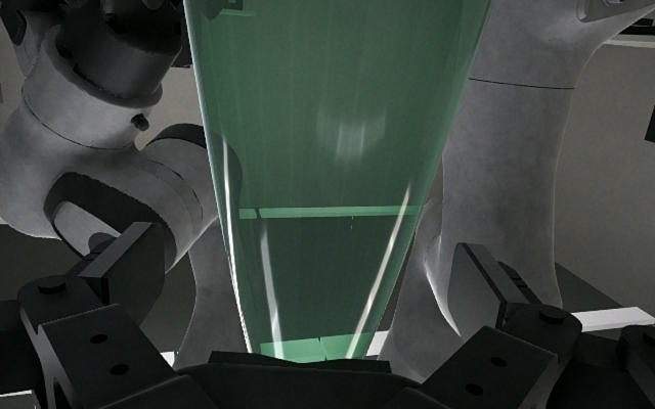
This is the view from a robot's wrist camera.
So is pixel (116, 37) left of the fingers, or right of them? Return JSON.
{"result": "left"}

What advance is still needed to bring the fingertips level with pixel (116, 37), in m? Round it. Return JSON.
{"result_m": 0.20}

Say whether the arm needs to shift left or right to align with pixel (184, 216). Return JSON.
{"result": "left"}

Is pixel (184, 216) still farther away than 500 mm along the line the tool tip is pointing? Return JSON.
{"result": false}

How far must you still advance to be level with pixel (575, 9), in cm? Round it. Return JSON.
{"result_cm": 27}

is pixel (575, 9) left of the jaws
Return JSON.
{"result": false}

